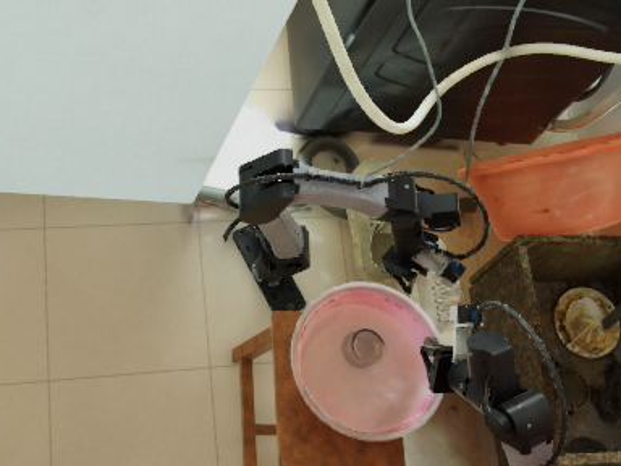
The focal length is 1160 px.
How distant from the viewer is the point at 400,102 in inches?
91.71

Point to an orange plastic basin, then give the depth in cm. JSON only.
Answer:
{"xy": [515, 201], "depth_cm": 228.8}

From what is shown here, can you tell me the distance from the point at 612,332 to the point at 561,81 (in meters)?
0.55

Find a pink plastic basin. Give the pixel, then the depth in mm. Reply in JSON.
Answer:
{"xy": [343, 400], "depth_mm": 1911}

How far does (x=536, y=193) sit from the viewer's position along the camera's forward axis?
225.6cm

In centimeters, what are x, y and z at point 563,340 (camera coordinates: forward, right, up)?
(241.9, 52.7, -22.4)

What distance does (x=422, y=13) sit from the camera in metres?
2.04

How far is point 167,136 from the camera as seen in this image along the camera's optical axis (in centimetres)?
203.8

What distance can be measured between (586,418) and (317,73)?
88.7cm

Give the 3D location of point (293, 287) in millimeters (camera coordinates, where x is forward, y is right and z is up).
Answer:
(2308, -34, -108)

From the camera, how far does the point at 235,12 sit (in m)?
1.70

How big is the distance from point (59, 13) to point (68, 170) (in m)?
0.50

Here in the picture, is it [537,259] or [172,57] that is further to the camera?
[537,259]

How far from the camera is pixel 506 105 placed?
2373mm

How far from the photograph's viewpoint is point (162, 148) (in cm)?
207.5

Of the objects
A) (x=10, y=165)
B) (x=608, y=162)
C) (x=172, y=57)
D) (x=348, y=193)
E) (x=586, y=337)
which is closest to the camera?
(x=172, y=57)

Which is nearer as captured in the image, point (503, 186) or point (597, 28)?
point (597, 28)

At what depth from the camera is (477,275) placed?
94.66 inches

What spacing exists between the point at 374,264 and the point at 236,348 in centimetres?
32.0
